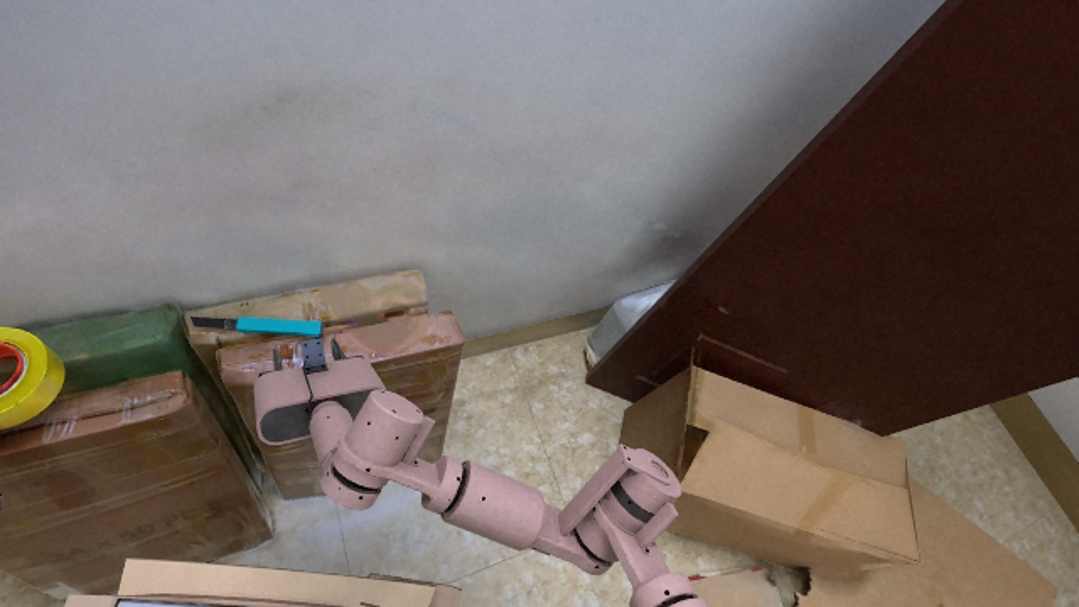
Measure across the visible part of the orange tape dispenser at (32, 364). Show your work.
Real span ≈ 11.3 cm
Opposite edges: (32, 334), (32, 418)
Apparent span = 418 − 334 = 84 px
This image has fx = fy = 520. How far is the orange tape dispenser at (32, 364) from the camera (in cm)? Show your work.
Distance from the camera = focal length × real span ÷ apparent span = 520 × 11.3 ÷ 84 = 70.0 cm
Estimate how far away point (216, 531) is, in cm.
116.3
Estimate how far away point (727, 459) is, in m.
1.295
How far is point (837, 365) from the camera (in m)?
1.268
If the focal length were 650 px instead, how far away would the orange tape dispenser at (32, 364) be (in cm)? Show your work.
Distance from the camera = focal length × real span ÷ apparent span = 650 × 11.3 ÷ 84 = 87.4 cm
